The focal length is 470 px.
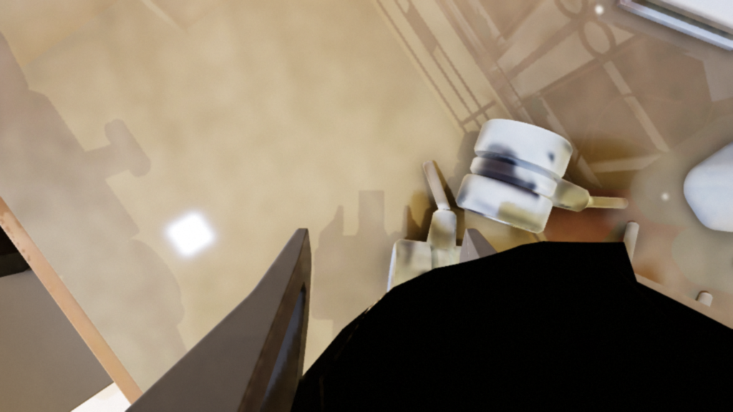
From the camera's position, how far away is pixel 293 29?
23.0cm

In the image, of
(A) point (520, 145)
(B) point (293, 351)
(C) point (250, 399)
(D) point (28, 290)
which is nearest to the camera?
(C) point (250, 399)

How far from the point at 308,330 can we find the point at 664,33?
22.9 cm

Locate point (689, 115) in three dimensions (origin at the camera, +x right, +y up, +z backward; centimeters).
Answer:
(16.0, 4.5, -23.2)

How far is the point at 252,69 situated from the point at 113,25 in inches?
2.81

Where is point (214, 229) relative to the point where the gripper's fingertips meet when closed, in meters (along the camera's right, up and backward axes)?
(-0.081, -0.001, -0.097)

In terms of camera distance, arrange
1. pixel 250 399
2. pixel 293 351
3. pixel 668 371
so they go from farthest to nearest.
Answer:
pixel 293 351 → pixel 250 399 → pixel 668 371

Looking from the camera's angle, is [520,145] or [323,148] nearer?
[520,145]

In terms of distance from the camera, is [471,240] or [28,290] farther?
[28,290]

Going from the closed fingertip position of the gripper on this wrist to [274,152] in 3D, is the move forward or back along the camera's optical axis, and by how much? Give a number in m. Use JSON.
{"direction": "forward", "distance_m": 0.096}

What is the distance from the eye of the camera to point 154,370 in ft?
0.772

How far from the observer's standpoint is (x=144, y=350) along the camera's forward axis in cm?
23.5

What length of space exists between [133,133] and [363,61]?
119mm

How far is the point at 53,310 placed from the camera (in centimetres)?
76.0

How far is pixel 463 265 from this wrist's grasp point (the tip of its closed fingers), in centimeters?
11.9

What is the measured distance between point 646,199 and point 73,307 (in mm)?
296

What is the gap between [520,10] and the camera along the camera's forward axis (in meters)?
0.230

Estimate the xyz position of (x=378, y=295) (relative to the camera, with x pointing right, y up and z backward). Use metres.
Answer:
(0.006, -0.045, -0.234)

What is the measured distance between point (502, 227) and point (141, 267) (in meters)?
0.181

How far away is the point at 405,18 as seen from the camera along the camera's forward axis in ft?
0.754

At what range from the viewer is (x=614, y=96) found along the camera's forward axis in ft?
0.758

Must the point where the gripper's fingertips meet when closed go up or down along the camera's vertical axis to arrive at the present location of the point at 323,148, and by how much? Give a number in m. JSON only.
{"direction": "up", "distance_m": 0.039}

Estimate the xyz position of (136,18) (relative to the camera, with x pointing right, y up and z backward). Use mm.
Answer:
(-113, 92, -229)

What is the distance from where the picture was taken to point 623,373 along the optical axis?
0.067ft

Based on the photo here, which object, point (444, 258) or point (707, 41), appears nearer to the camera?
point (444, 258)

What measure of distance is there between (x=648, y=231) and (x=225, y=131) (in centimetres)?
21.6

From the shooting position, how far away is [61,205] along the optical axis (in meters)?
0.232
